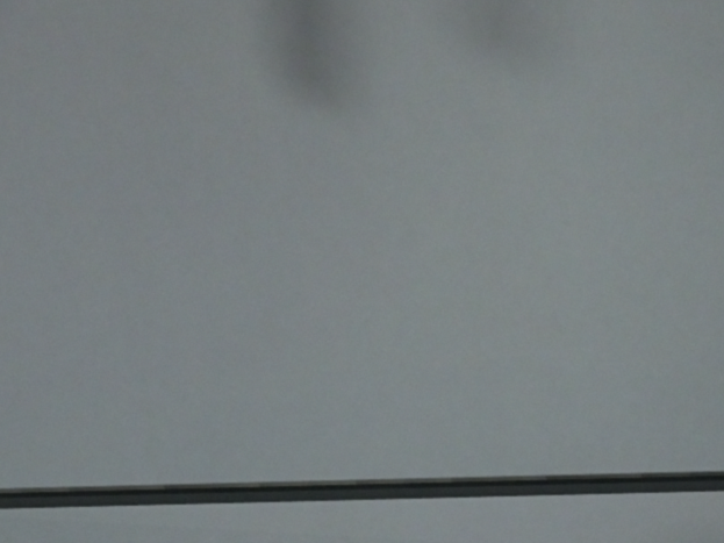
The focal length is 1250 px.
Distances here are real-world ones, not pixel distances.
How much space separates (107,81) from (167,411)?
0.046 meters

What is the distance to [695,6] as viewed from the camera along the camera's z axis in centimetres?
13.4

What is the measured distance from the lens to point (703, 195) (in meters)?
0.146

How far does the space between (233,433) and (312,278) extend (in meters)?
0.027

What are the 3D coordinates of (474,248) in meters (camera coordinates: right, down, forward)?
(0.014, -0.003, 0.151)

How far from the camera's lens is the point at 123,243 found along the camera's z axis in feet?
0.506

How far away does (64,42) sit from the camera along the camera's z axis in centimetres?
14.1

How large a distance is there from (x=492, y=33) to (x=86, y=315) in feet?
0.204

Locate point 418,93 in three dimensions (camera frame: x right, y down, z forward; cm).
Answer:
(0.6, -2.0, 14.1)

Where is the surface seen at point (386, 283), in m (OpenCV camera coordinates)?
(0.003, 0.001, 0.155)

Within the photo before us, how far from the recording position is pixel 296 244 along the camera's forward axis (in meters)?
0.153

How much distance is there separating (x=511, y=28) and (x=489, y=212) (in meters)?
0.023

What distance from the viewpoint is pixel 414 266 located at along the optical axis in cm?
15.3

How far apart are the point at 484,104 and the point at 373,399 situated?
44mm

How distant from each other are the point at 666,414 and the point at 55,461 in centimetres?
8.2

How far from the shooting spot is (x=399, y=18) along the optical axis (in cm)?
13.7

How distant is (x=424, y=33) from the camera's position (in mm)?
138

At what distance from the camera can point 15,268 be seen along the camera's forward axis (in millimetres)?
157
